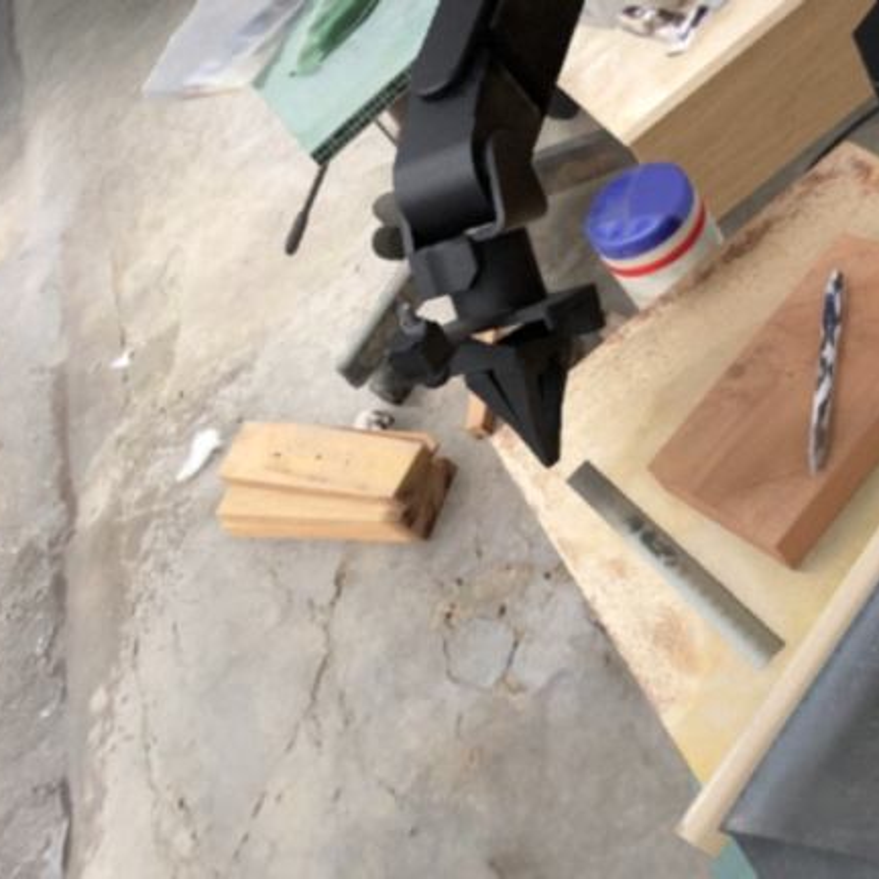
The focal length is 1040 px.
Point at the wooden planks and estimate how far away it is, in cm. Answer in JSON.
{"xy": [397, 466], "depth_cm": 123.5}
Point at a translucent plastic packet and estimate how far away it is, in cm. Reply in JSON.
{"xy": [216, 43], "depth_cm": 135.3}
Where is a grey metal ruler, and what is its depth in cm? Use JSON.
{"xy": [595, 483], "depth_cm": 67.7}
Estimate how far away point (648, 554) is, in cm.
62.3
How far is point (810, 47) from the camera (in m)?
1.220
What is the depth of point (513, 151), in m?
0.600
